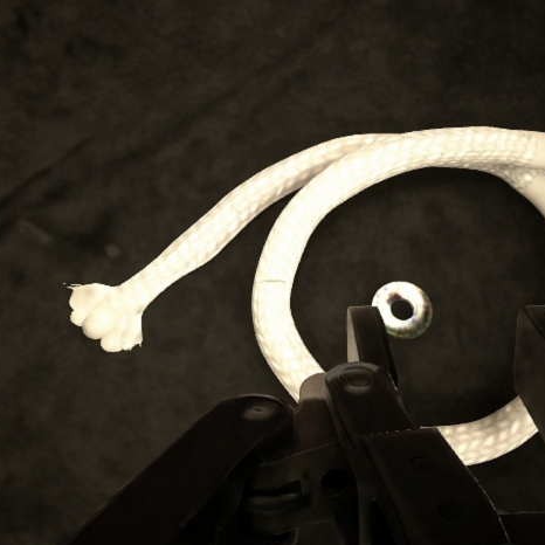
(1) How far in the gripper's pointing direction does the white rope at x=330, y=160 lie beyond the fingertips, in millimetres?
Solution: 104 mm
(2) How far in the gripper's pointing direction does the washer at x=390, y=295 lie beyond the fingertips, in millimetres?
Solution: 82 mm
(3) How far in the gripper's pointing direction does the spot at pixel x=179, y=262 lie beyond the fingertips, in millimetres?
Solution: 78 mm
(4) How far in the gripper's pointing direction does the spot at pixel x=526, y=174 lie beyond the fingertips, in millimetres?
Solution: 105 mm
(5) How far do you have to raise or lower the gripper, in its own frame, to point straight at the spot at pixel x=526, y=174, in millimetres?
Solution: 26 mm up
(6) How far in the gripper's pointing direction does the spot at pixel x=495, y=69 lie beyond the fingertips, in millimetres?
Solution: 149 mm
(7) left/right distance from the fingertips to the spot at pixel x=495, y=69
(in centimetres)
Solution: 4.5 cm to the right
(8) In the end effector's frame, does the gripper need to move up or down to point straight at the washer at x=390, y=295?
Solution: down
